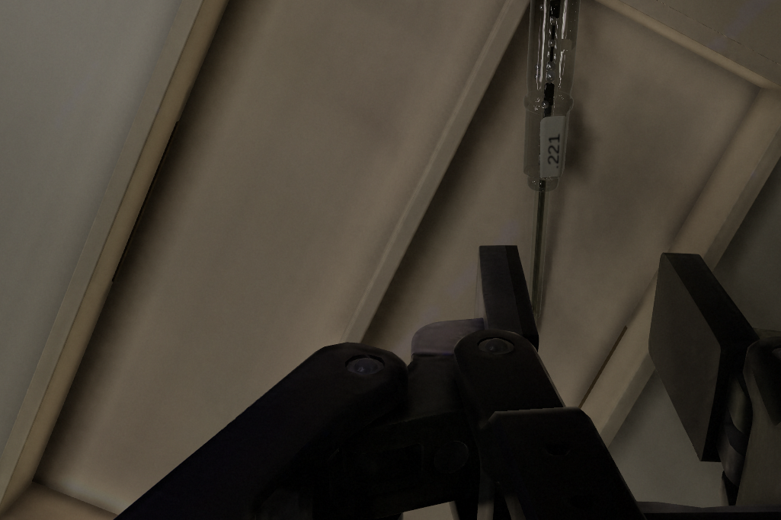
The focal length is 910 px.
Expressed in the hand's own frame, the displacement to pixel <686, 81> is 5.8cm right, 1.1cm up and 14.2cm forward.
Moving straight along its axis, the tool tip reaches the level of the screwdriver @ <563, 23> after 10.8cm.
The up/down move of the end effector in its own frame that lines it up with the screwdriver @ <563, 23> is 3.5cm up.
